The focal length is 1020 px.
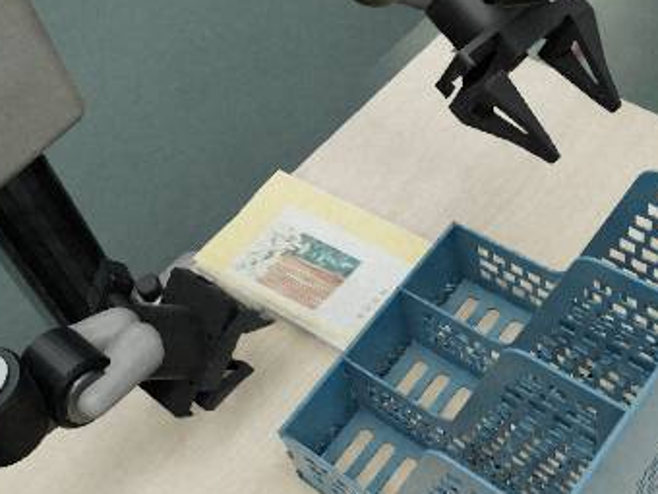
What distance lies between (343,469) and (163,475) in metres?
0.17

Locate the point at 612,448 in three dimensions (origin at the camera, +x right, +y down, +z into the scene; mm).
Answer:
(161, 114, 599)

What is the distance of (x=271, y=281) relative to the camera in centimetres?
101.3

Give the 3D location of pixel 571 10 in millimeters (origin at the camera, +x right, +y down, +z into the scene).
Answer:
(173, -169, 740)

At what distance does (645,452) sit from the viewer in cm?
68.7

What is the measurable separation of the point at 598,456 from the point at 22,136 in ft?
1.97

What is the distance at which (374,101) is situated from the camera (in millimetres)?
1165

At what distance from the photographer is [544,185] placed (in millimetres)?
1051

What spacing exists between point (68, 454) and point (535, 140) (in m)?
0.53

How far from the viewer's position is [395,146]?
1.12 meters

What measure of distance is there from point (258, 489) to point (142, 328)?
0.821 ft

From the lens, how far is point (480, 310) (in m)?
0.97

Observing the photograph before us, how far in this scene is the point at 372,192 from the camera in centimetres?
108.8

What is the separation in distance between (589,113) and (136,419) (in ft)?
1.85

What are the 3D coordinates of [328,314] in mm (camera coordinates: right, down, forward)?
(-1, 64, 973)

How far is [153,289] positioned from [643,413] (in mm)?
1082

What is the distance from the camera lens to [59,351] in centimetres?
69.7

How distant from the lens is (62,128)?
0.97 metres
